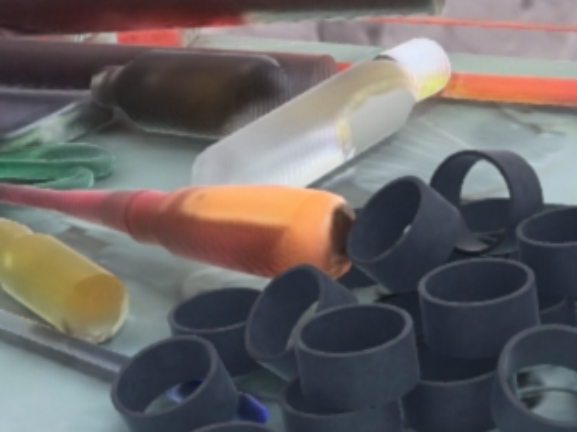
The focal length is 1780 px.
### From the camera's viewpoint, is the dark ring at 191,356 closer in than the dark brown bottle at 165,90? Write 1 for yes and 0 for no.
1

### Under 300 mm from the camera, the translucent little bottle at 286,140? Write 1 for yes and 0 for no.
0

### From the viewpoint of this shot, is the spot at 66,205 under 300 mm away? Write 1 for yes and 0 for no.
0

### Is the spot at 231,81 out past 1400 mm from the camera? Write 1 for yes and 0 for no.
0

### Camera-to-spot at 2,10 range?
The depth is 777 mm.

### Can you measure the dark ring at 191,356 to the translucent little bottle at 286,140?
Best guess: 149 mm.

